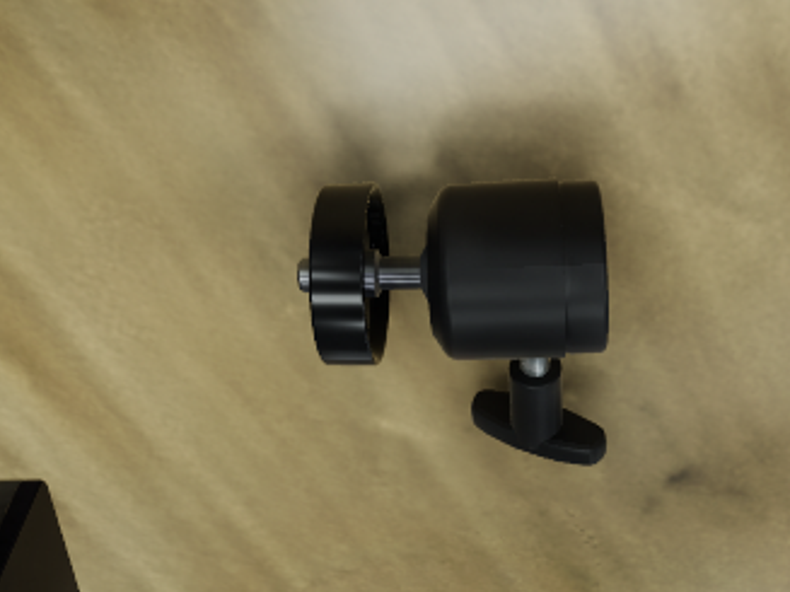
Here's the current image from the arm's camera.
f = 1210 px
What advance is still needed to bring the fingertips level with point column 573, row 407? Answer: approximately 8.1 cm
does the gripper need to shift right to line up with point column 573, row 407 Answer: yes
